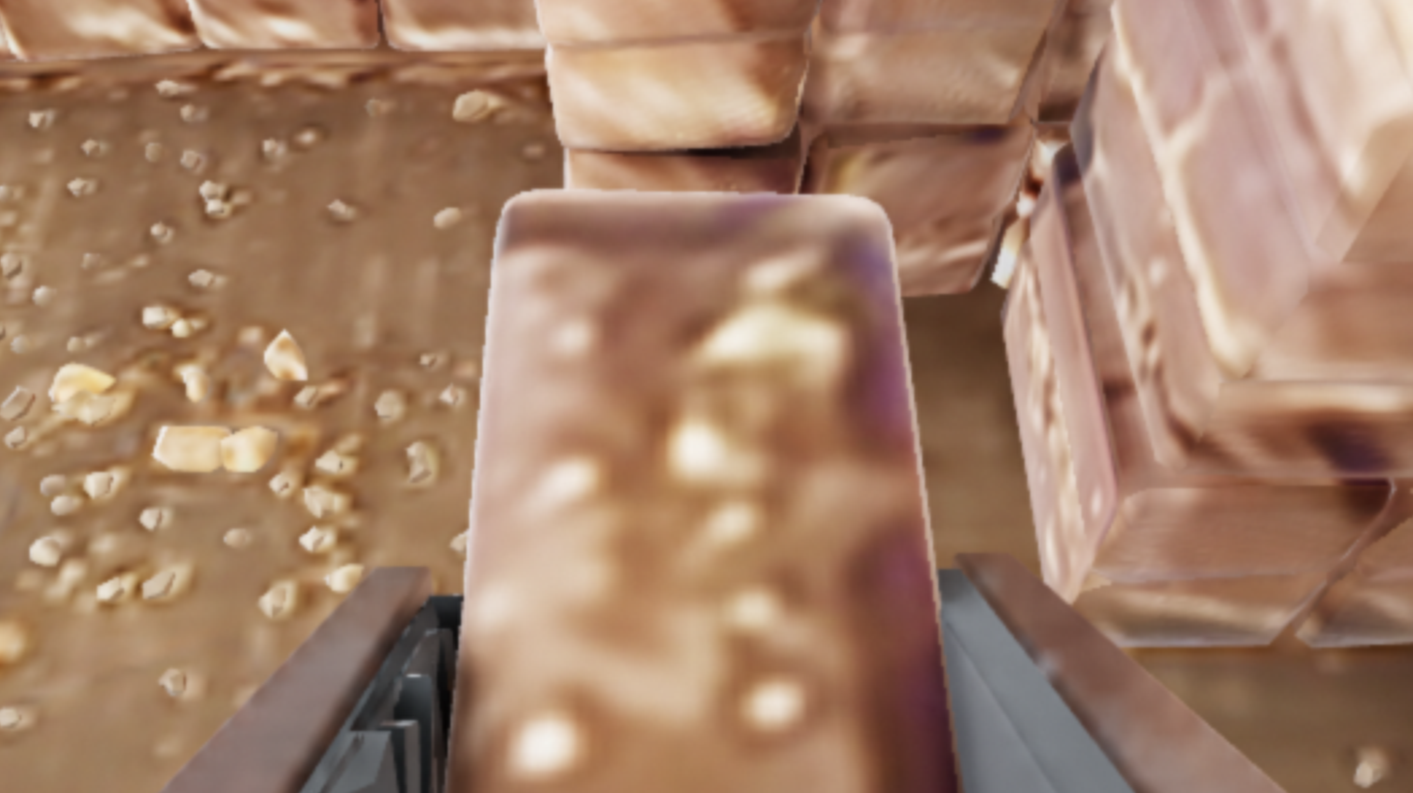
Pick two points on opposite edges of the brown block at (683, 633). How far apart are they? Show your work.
Real size ≈ 2.8 cm
Endpoints: (461, 628), (943, 639)
Size in pixels = √((943 - 461)² + (639 - 628)²) = 482 px
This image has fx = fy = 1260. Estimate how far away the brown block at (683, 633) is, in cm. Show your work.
Distance from the camera = focal length × real size / size in pixels = 1260 × 2.8 / 482 = 7.3 cm
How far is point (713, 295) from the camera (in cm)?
8.6
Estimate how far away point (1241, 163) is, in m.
0.116
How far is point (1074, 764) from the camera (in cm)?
5.4
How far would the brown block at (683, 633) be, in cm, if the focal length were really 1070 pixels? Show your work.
Distance from the camera = focal length × real size / size in pixels = 1070 × 2.8 / 482 = 6.2 cm
